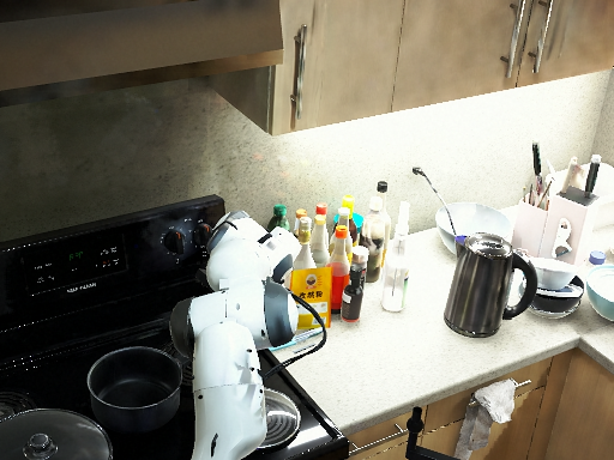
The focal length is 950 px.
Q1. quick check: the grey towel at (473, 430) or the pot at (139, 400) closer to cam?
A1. The pot.

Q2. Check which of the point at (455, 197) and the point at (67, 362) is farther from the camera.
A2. The point at (455, 197).

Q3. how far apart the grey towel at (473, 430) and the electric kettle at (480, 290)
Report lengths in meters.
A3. 0.36 meters.

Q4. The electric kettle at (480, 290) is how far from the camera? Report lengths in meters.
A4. 2.36 meters.

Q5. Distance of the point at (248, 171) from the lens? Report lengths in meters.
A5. 2.41 meters.

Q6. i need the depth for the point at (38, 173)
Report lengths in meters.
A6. 2.10 meters.

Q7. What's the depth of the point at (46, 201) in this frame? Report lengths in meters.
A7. 2.14 meters.

